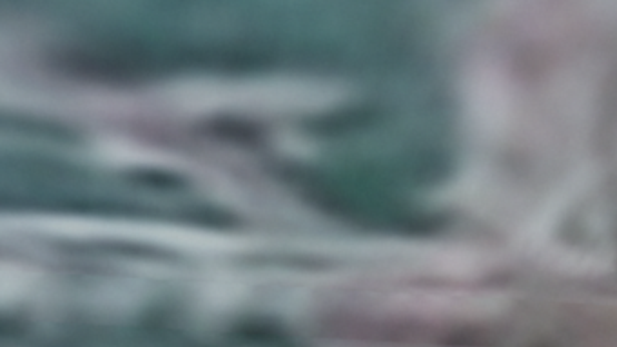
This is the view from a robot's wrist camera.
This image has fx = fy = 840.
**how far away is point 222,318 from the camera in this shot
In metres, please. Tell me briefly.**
0.075 m or so.

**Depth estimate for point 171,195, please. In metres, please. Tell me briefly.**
Roughly 0.066 m.

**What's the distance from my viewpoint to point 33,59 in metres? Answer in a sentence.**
It's 0.054 m away.

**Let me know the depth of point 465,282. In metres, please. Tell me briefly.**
About 0.073 m.

